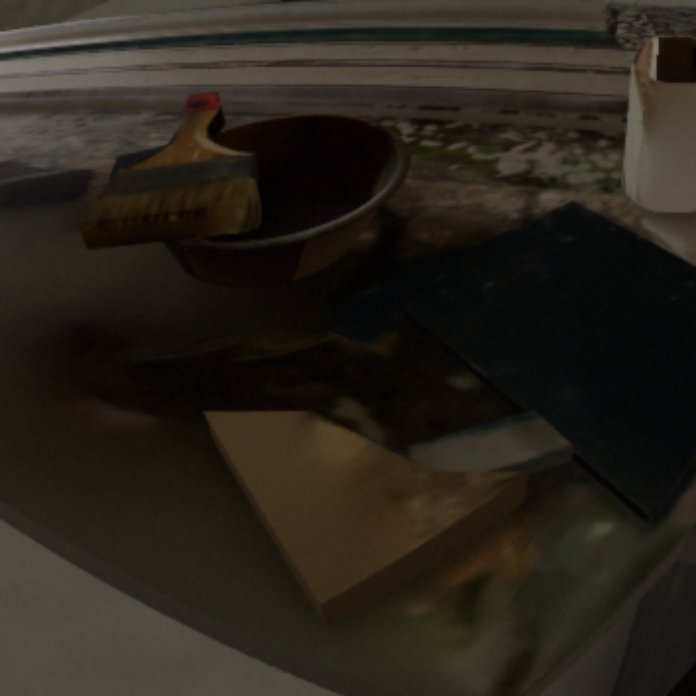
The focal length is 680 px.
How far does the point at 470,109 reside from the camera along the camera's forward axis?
51.9cm

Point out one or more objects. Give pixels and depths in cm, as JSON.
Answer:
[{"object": "wooden block", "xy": [343, 522], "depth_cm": 24.2}, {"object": "white cup", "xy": [689, 67], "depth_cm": 41.4}, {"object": "dark blue square", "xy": [661, 323], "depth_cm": 31.5}, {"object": "cream molding", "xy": [523, 20], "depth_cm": 69.9}, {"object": "paintbrush", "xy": [189, 187], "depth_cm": 36.4}]

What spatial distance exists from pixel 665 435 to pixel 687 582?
410 millimetres

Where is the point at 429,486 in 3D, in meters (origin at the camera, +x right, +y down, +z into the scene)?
(0.031, 0.052, 0.249)

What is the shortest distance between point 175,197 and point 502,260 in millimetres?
186

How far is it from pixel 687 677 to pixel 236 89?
649 mm

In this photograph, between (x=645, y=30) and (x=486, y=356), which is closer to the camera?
(x=486, y=356)

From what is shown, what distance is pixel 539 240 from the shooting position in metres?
0.38

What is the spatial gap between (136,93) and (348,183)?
346mm

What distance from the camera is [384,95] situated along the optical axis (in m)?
0.55

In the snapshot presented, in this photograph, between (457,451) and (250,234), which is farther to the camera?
(250,234)

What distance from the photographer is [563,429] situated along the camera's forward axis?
27.8 cm

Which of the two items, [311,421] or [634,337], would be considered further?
[634,337]

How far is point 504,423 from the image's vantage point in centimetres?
27.9

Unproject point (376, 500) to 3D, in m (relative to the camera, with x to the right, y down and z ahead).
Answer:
(0.011, 0.056, 0.247)

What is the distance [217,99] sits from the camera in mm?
476

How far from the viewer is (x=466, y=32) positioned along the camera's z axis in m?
0.68

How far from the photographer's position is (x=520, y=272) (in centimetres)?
36.1
